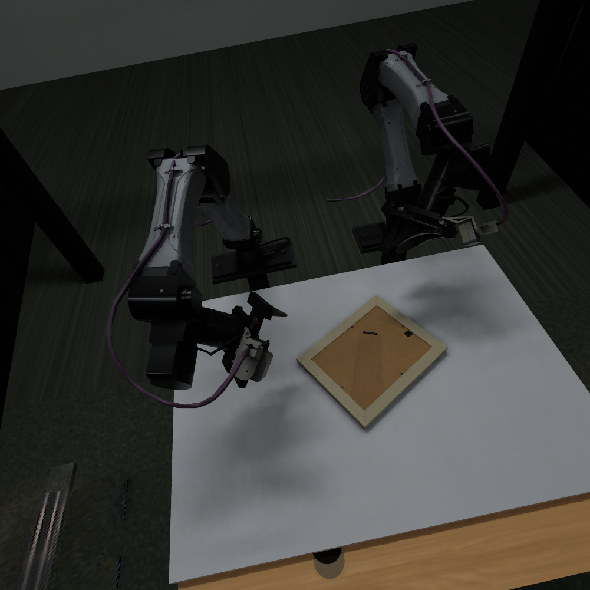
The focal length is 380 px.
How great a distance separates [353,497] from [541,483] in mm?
309

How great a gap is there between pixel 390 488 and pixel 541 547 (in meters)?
0.23

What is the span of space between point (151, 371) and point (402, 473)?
45.7cm

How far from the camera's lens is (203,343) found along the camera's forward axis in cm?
57.8

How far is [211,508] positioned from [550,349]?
0.72 m

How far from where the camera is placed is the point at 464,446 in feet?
2.19

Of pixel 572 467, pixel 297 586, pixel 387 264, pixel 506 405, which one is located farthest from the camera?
pixel 387 264

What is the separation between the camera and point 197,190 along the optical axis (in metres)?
0.57

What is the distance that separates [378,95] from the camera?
822 millimetres

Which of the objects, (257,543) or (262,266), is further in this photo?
(262,266)

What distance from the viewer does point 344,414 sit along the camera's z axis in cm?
72.8

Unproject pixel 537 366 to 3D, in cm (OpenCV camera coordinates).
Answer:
(48.1, 14.1, 74.6)

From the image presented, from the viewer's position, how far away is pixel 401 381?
738mm

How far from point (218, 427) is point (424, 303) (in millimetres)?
525

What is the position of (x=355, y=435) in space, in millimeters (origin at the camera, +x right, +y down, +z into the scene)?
(112, 262, 701)

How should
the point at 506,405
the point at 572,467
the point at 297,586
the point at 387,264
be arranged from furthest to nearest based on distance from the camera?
the point at 387,264 → the point at 506,405 → the point at 572,467 → the point at 297,586

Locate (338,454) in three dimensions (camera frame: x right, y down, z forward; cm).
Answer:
(7.8, 28.9, 68.4)

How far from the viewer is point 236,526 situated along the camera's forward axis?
629mm

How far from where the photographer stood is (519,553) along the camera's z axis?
58.0 centimetres

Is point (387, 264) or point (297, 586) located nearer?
point (297, 586)

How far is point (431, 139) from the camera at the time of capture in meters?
0.66

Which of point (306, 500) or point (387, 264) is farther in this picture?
point (387, 264)

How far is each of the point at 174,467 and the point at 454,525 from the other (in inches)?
19.45
